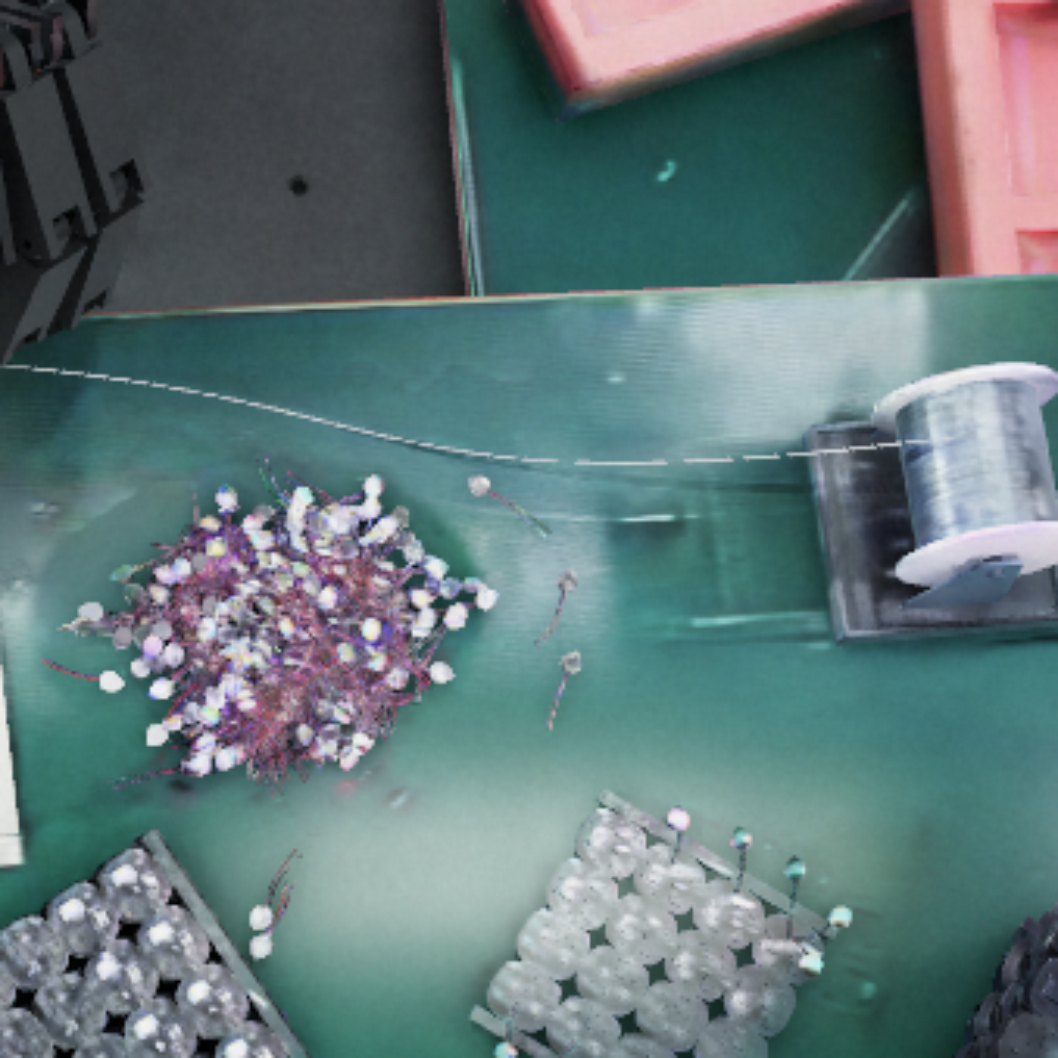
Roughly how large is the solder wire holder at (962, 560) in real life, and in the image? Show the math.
Physical size ~ 9.8 cm
Edges: (815, 529), (1054, 489)
Size in pixels = sqrt((1054 - 815)**2 + (529 - 489)**2) = 242 px
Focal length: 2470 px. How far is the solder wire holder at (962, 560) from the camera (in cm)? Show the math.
Distance = focal length * physical size / size in pixels = 2470 * 9.8 / 242 = 100.0 cm
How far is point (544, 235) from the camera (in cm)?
137.8
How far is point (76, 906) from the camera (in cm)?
92.5
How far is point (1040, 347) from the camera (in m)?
1.019
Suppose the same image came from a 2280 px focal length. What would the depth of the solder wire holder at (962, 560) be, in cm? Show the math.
Distance = focal length * physical size / size in pixels = 2280 * 9.8 / 242 = 92.3 cm
